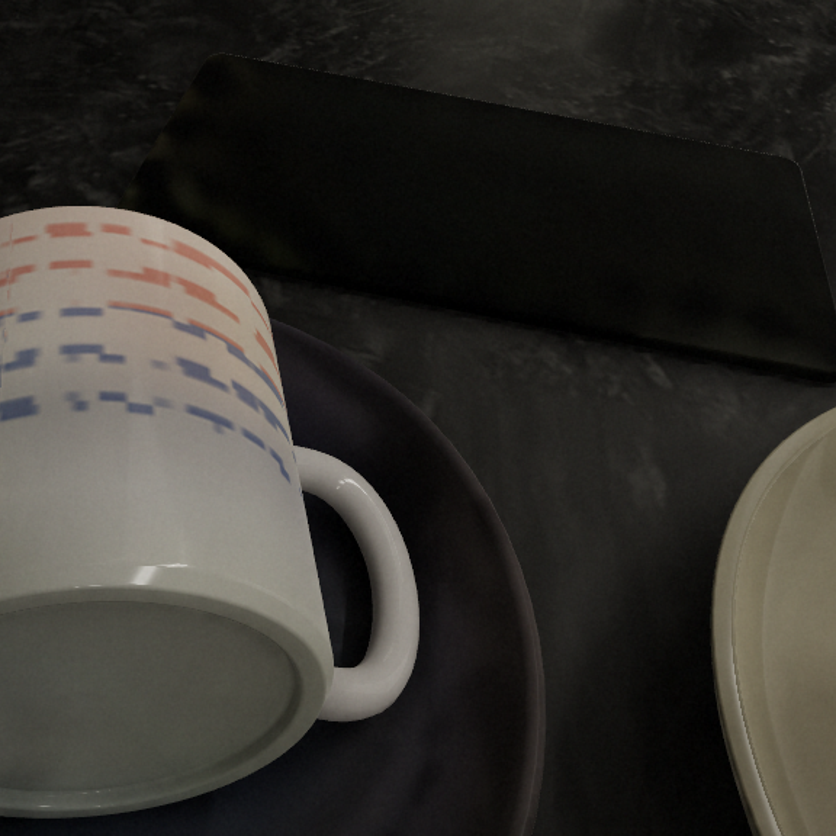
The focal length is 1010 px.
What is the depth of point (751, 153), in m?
0.41
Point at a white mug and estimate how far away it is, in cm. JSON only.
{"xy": [37, 585], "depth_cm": 13.9}
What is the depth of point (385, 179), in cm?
36.6
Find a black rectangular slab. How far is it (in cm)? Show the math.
Pixel: (266, 138)
Opposite edges: (154, 142), (827, 274)
Apparent size = √((827 − 154)² + (274 − 142)²) = 686 px
Physical size ≈ 24.3 cm
Depth = focal length × physical size ÷ apparent size = 1010 × 24.3 ÷ 686 = 35.8 cm
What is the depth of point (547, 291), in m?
0.33
